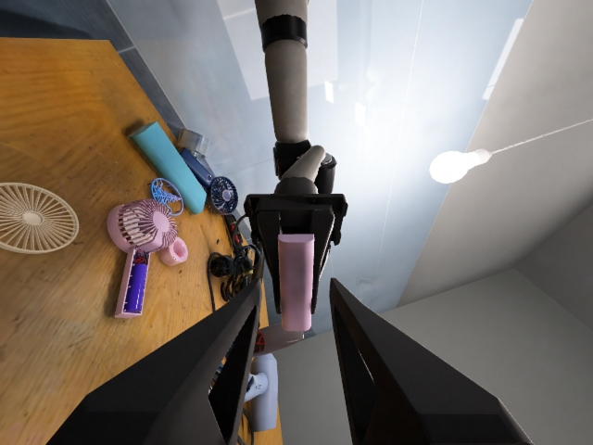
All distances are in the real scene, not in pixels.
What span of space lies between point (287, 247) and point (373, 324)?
0.203ft

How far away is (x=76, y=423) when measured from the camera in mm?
34

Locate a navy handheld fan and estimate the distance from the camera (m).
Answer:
(204, 178), 0.453 m

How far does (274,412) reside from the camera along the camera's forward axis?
0.368m

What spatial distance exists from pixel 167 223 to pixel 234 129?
343 mm

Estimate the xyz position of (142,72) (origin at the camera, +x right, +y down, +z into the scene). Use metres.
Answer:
(-0.317, -0.307, 0.387)

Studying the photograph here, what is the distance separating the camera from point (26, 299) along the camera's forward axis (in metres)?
0.139

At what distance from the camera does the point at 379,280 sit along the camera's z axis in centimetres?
140.9

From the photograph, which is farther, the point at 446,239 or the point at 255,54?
the point at 446,239

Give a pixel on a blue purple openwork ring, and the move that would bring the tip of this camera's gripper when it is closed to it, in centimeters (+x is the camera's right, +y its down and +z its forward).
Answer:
(165, 195), offset (-22.3, -8.5, 21.0)

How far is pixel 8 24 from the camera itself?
31.3 cm

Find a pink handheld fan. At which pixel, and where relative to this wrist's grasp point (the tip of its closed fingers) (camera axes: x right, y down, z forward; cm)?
(157, 231), offset (-17.6, -2.7, 12.7)

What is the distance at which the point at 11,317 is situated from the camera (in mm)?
130

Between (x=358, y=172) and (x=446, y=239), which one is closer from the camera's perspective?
(x=358, y=172)

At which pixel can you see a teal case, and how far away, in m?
[157,151], 0.318 m

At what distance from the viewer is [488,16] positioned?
1.505 feet

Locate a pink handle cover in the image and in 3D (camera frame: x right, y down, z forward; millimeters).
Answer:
(296, 267), at (0, 28, 118)

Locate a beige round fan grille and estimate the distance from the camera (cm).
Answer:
[36,222], 15.7 cm

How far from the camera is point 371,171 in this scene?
2.291ft

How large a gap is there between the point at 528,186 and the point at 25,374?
171.3 centimetres

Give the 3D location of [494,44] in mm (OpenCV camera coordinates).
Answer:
(528, -476, 503)

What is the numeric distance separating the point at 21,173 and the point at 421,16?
72.3 centimetres

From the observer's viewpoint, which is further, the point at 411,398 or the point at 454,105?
the point at 454,105
